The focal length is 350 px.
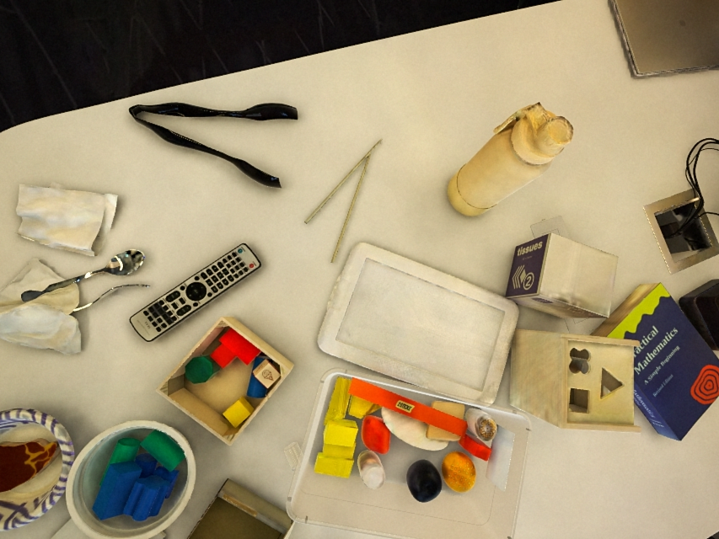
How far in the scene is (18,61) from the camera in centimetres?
135.5

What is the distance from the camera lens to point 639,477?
632mm

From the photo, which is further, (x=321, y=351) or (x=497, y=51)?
(x=497, y=51)

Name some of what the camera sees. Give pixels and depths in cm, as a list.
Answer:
- wooden shape sorter (536, 379): 55.2 cm
- white bin lid (394, 303): 61.7 cm
- yellow block (333, 430): 54.3 cm
- blue book (670, 367): 62.1 cm
- long blue block (121, 482): 49.0 cm
- white napkin (47, 223): 57.6 cm

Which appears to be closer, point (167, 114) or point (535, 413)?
point (535, 413)

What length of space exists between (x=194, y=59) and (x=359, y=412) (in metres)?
1.51

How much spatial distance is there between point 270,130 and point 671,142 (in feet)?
2.91

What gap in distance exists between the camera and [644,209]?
709 mm

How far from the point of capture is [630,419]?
50.8 cm

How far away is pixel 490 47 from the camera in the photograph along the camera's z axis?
0.72 meters

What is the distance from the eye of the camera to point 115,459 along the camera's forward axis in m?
0.52

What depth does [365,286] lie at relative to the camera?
0.61 meters

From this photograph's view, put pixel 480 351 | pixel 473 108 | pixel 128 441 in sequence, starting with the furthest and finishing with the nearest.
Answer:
pixel 473 108 → pixel 480 351 → pixel 128 441

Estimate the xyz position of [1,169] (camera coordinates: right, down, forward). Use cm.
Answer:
(-55.3, -15.5, 58.7)

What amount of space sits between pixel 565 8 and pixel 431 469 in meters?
1.01

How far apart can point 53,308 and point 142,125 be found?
0.32m

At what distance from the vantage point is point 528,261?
0.60 m

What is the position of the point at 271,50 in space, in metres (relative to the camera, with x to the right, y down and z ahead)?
(-0.355, -0.909, 1.469)
